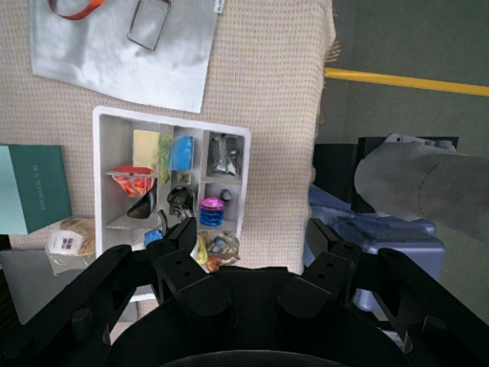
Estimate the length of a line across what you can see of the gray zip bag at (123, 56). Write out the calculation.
Real size ≈ 34.8 cm
Edges: (30, 56), (209, 56)
Size in pixels = 209 - 30 = 179 px
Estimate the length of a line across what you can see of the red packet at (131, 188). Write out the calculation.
Real size ≈ 2.2 cm
Edges: (131, 196), (133, 176)
Size in pixels = √((133 - 131)² + (196 - 176)²) = 20 px
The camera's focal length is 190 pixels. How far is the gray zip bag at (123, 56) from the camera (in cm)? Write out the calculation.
Depth = focal length × real size / size in pixels = 190 × 34.8 / 179 = 36.9 cm
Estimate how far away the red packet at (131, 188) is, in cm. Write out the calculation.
Depth = focal length × real size / size in pixels = 190 × 2.2 / 20 = 20.9 cm
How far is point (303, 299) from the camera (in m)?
0.057
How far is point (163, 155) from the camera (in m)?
0.207
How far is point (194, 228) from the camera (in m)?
0.142
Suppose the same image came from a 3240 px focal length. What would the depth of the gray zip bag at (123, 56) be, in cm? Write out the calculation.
Depth = focal length × real size / size in pixels = 3240 × 34.8 / 179 = 629.9 cm
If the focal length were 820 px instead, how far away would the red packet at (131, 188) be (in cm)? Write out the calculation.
Depth = focal length × real size / size in pixels = 820 × 2.2 / 20 = 90.2 cm
